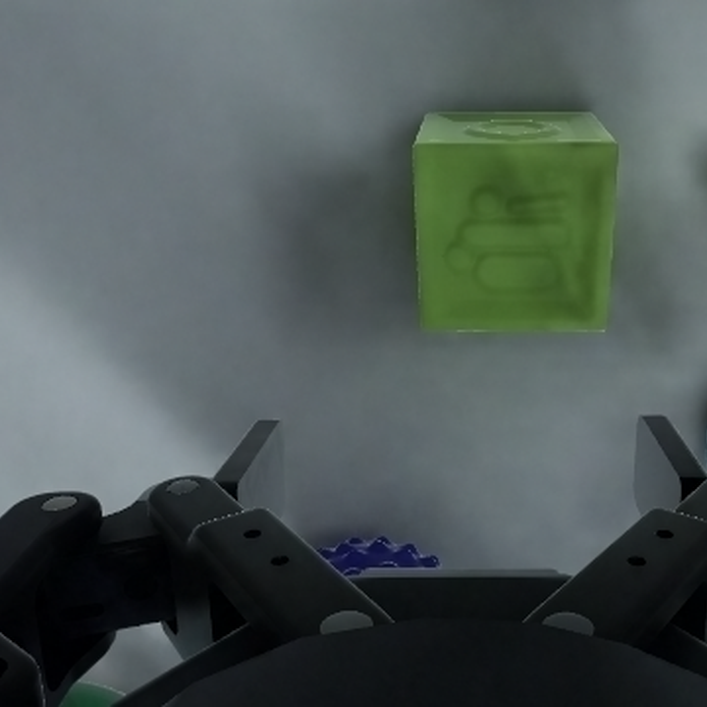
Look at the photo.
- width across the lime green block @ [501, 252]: 5.4 centimeters
